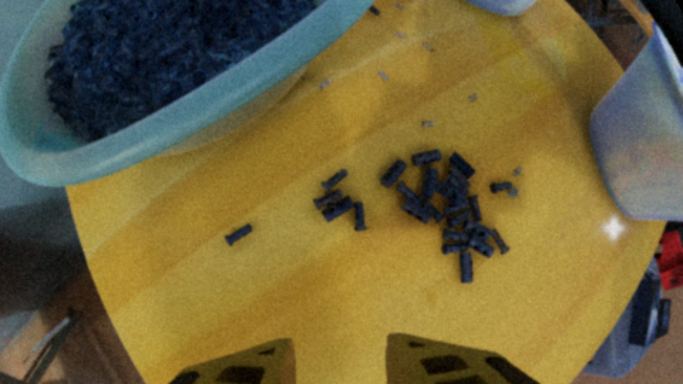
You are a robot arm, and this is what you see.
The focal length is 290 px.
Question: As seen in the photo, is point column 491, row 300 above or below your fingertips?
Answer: above

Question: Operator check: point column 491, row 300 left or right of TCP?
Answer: right

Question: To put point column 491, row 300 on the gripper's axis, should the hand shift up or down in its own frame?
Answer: down

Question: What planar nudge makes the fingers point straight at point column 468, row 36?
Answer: 117 mm right, 148 mm up

